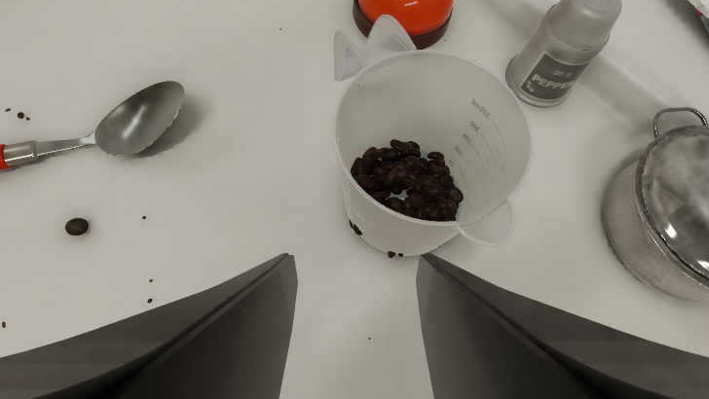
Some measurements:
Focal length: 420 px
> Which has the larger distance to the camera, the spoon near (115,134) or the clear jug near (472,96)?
the spoon
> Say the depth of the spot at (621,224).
234 mm
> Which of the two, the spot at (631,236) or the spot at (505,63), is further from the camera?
the spot at (505,63)
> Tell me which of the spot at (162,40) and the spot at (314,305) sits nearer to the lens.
the spot at (314,305)
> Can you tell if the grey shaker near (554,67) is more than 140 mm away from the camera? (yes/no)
yes
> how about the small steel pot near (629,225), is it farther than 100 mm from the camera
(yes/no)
yes
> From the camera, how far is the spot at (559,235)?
249 mm
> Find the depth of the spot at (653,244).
216 mm
